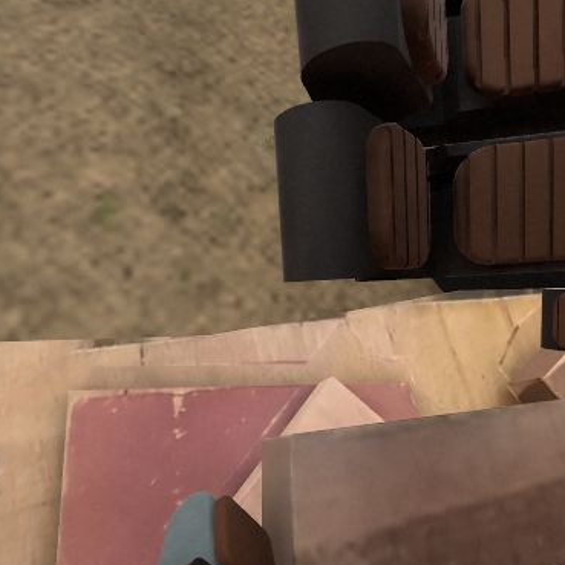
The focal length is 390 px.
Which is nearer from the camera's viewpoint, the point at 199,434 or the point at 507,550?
the point at 507,550

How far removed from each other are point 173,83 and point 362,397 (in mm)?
1371

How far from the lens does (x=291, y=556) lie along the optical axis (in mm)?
72

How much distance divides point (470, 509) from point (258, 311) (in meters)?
0.965

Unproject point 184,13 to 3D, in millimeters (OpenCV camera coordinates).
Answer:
(-347, -946, 1477)

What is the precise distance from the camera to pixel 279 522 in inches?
3.24

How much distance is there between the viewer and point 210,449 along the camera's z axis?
18.0 cm

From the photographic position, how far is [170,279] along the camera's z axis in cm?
102.4

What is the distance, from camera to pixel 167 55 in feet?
4.488

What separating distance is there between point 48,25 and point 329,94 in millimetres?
1645

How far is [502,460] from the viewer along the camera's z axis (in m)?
0.089

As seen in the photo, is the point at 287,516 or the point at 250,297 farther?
the point at 250,297

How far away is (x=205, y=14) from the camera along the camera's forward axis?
59.10 inches

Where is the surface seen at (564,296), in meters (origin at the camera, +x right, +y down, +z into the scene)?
(0.086, 0.005, 0.117)

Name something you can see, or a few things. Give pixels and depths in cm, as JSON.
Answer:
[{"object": "brown wood bar", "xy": [328, 515], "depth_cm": 7.5}]

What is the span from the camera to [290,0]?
1656mm

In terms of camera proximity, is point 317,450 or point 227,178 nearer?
point 317,450
